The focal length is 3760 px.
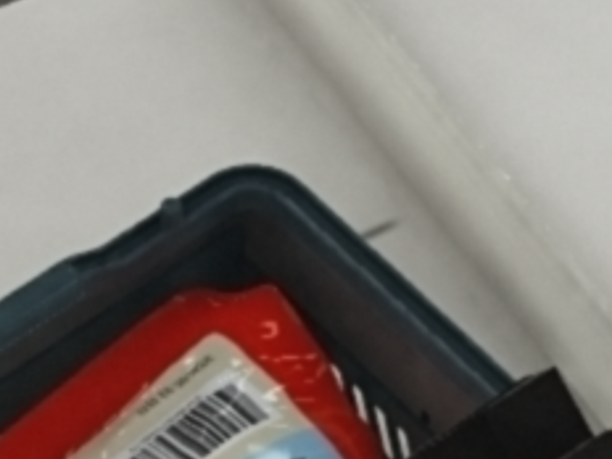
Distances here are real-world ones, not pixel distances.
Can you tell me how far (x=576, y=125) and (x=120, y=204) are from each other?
5.92 inches

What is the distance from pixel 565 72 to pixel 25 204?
183 mm

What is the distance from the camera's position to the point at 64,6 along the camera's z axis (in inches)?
48.65

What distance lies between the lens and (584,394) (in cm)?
114.3

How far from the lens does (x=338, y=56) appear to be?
3.971 ft

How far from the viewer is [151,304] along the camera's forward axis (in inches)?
39.25

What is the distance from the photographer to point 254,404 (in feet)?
3.14

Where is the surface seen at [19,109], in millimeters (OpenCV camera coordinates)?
(-92, -38, 1209)

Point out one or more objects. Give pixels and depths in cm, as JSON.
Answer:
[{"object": "table divider", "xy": [418, 133], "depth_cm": 117.9}]

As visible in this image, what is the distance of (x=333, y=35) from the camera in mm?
1207

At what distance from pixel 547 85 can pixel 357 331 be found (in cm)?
25.4

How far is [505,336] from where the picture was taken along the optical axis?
1.16 meters

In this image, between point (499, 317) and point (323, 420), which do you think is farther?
point (499, 317)

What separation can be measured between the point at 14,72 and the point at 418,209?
14.0 centimetres

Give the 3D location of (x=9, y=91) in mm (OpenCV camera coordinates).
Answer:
(-95, -45, 1213)

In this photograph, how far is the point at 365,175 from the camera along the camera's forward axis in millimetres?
1197
